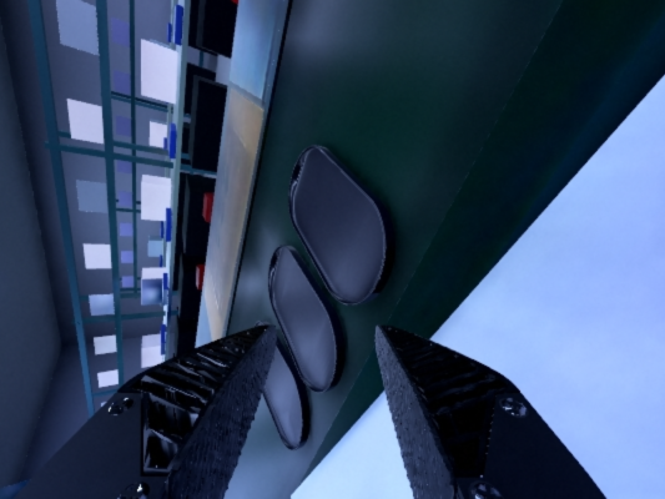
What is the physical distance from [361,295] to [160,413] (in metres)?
0.157

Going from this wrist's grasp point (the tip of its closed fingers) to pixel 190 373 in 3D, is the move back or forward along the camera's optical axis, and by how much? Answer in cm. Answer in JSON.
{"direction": "back", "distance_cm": 4.4}

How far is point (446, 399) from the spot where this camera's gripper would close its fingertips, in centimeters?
6.1

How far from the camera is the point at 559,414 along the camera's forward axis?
0.348 feet

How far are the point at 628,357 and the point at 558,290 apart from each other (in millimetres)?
28

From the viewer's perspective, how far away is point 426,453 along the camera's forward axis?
0.195ft

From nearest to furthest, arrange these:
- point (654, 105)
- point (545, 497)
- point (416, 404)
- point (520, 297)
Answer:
point (545, 497)
point (416, 404)
point (654, 105)
point (520, 297)

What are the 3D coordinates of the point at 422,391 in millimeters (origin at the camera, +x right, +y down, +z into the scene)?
(22, 35, 68)

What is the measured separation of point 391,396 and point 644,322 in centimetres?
8.5

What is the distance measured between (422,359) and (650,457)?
81 mm

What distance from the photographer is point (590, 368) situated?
0.324 ft

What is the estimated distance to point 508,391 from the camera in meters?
0.067

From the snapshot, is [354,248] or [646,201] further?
[354,248]

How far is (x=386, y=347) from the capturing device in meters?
0.096

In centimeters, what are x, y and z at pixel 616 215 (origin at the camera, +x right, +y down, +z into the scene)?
(9.8, -1.2, 9.4)

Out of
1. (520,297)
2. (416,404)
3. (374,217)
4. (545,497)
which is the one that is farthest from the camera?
(374,217)

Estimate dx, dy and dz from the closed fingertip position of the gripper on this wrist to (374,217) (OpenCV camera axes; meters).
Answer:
(0.034, -0.059, 0.079)

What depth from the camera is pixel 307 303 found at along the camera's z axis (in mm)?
284

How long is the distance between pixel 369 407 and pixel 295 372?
0.121 metres

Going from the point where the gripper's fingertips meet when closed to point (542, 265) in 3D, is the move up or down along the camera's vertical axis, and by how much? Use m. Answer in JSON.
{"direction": "up", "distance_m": 0.029}

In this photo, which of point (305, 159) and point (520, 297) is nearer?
point (520, 297)

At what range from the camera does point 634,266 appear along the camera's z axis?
0.090 meters

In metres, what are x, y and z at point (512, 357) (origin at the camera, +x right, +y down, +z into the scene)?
(0.080, 0.047, 0.121)

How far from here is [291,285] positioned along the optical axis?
0.319 m

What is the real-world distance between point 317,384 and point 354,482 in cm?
7.8

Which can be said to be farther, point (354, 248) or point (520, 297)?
point (354, 248)

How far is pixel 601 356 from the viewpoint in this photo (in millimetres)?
96
